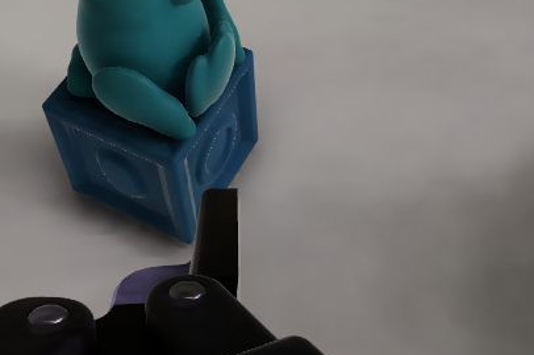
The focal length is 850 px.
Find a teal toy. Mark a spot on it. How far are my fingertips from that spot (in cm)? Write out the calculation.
Where the fingertips would meet: pixel (398, 217), depth ≈ 17.0 cm
Teal toy: pixel (175, 59), depth ≈ 26.2 cm
Forward = object depth − fingertip depth = 26.2 − 17.0 = 9.2 cm
Right of the fingertips ≈ -5.3 cm
Down from the fingertips ≈ -3.6 cm
Distance = √(forward² + right² + down²) = √(9.2² + (-5.3)² + (-3.6)²) = 11.2 cm
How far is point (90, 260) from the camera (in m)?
0.307
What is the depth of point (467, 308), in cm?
29.0
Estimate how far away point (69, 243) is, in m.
0.312
